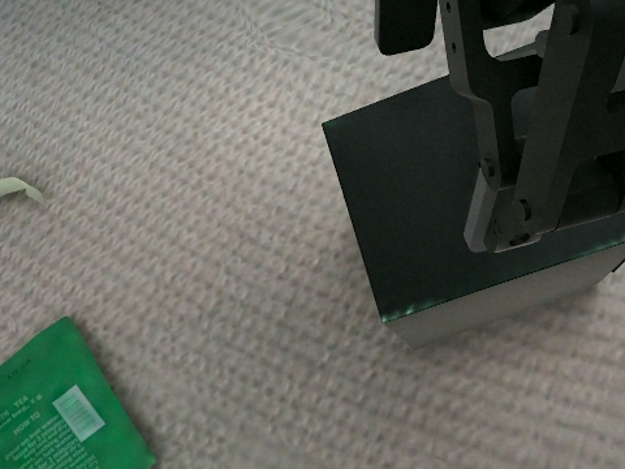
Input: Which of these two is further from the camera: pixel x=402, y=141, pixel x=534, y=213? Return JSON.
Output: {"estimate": "pixel x=402, y=141"}
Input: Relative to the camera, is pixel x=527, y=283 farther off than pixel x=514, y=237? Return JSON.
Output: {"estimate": true}
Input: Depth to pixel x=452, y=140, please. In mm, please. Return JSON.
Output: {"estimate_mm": 237}
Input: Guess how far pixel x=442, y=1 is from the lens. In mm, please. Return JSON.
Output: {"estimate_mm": 144}
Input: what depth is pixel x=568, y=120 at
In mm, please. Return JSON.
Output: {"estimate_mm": 111}
